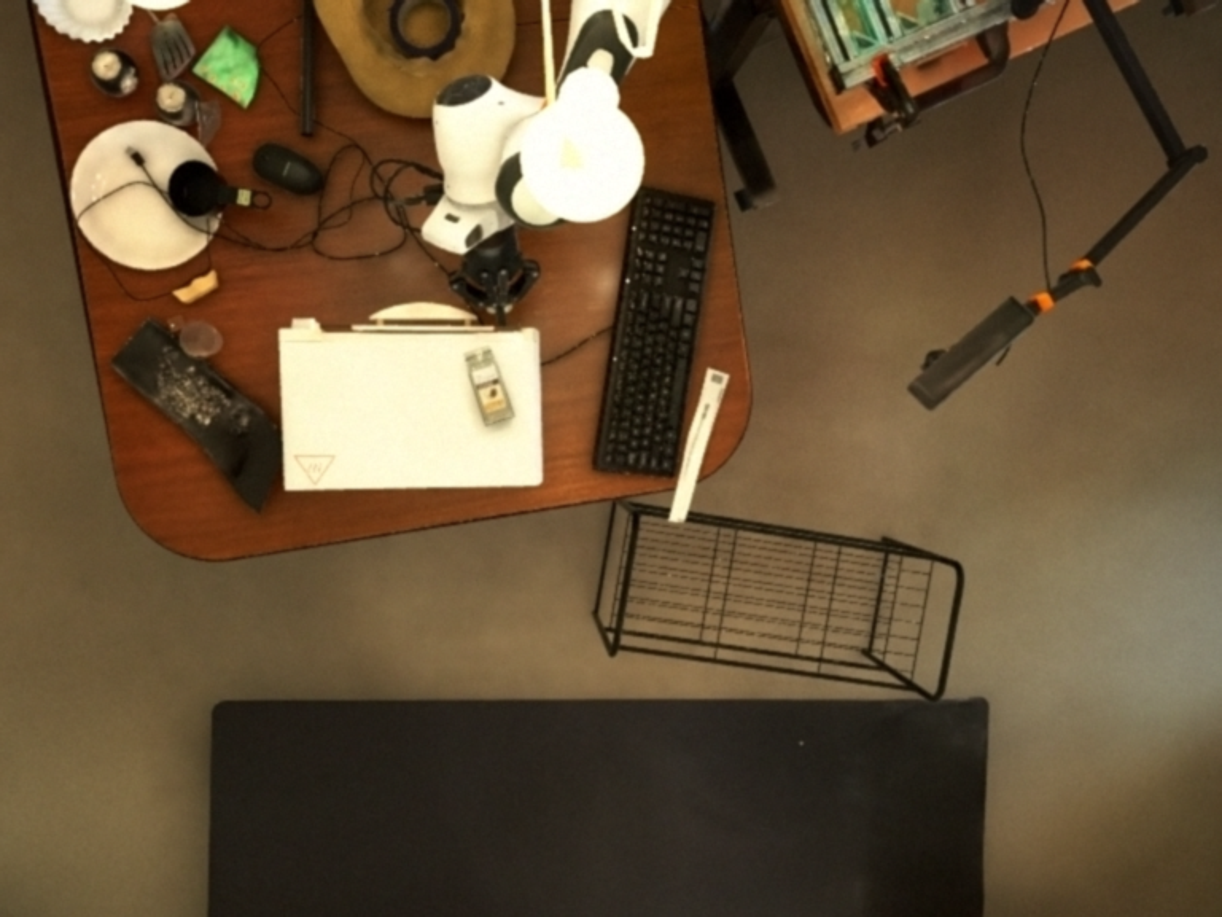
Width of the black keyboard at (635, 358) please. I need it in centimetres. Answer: 14 cm
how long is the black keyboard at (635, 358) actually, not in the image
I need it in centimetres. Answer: 45 cm
